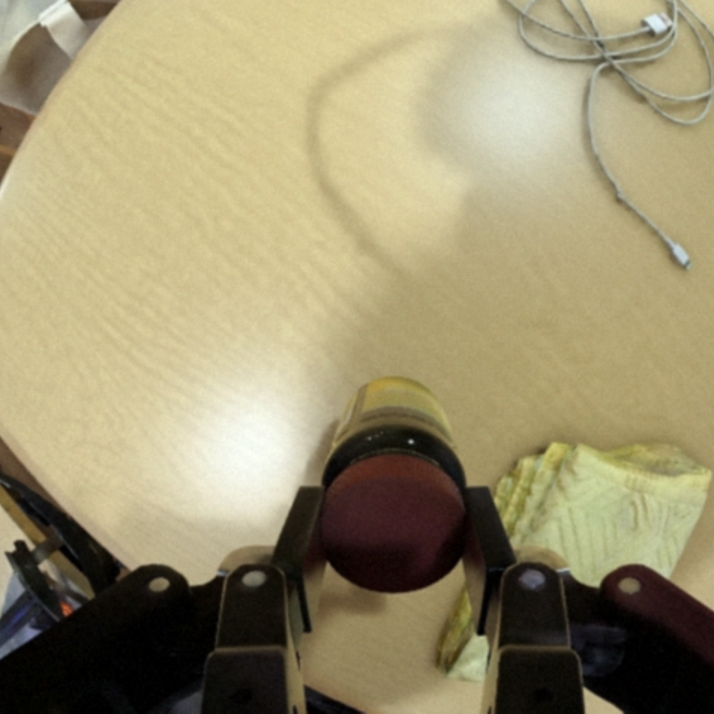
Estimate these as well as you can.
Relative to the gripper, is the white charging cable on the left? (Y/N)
N.
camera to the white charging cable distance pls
Approximately 20.2 centimeters.
